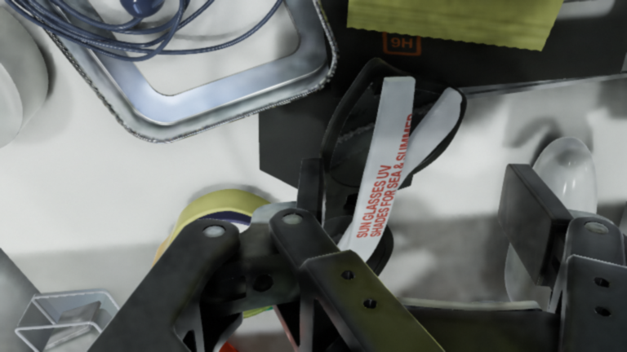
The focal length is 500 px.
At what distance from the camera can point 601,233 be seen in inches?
4.71

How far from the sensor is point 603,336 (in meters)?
0.083

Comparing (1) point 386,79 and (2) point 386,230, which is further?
(2) point 386,230

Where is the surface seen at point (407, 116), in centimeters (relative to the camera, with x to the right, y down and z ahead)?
(2.8, -1.8, 14.7)

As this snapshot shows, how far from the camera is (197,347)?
0.341 ft

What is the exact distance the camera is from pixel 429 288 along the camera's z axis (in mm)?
254

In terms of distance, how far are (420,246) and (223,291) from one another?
0.133 metres

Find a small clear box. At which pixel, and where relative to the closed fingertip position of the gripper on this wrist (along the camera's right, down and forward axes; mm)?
[91, 305], offset (-145, 64, 83)

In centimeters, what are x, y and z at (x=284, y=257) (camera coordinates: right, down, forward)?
(-0.7, 1.8, 11.3)

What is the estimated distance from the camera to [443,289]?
25.4 cm

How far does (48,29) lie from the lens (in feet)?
0.506

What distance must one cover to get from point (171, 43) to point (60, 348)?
18.2cm

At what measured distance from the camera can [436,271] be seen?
24.5cm

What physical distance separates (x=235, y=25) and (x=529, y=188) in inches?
4.09

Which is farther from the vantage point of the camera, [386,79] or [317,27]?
[317,27]

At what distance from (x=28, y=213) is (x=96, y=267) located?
0.043m

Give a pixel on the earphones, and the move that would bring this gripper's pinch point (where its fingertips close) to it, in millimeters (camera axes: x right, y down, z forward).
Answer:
(144,9), offset (-83, -52, -22)

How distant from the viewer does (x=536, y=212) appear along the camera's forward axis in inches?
5.51

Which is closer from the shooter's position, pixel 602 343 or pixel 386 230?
pixel 602 343
